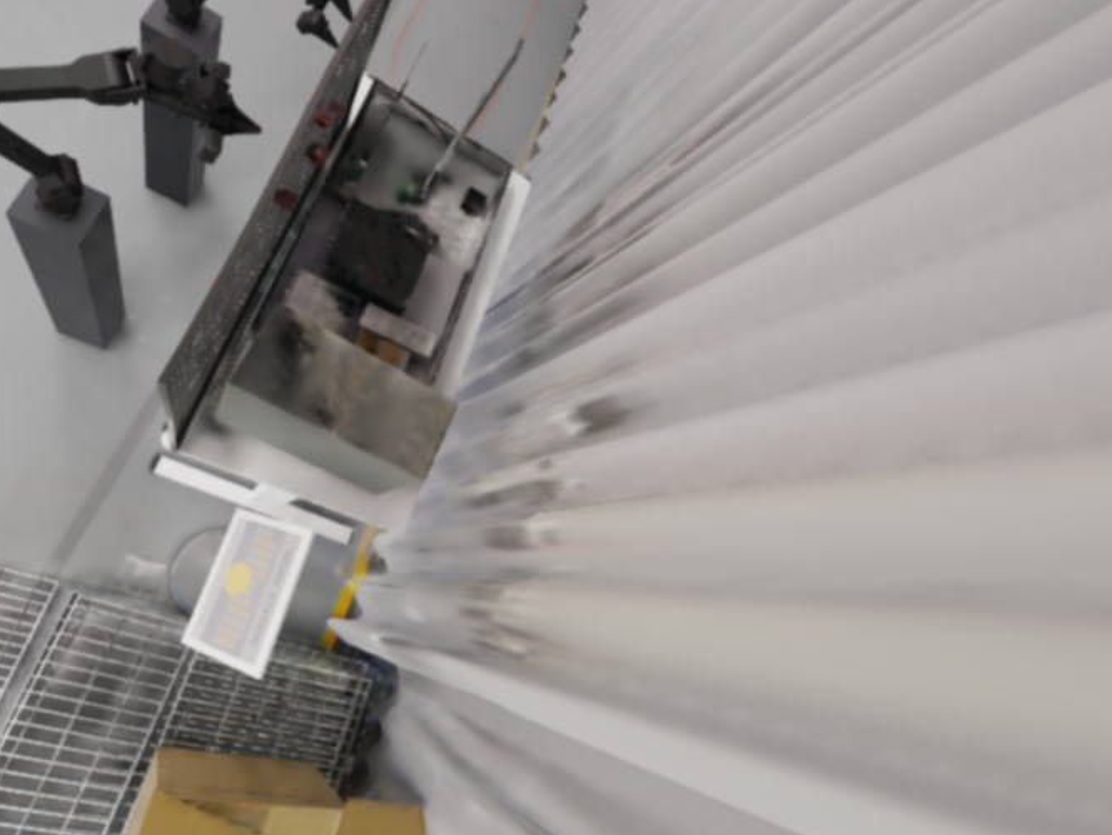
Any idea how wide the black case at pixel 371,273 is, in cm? 23 cm
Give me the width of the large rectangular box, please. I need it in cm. 42 cm
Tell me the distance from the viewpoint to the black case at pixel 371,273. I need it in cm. 167 cm
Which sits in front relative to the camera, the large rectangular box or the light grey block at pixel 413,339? the large rectangular box
